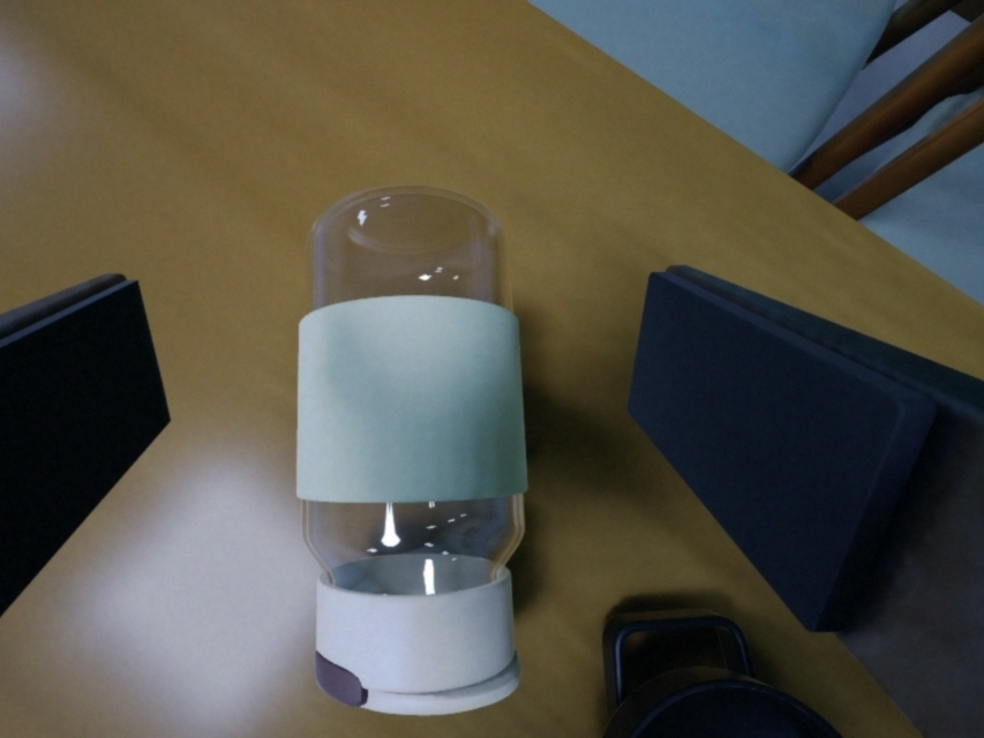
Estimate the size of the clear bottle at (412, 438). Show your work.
True size ≈ 12.3 cm
Edge pixels: (412, 183), (412, 594)
Size in pixels = 594 - 183 = 411 px
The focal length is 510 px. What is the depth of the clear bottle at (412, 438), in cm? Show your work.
Distance from the camera = focal length × true size / size in pixels = 510 × 12.3 / 411 = 15.3 cm
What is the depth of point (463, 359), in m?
0.15
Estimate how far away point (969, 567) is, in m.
0.04
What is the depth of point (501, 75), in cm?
25.6
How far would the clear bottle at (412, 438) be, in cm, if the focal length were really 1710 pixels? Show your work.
Distance from the camera = focal length × true size / size in pixels = 1710 × 12.3 / 411 = 51.2 cm
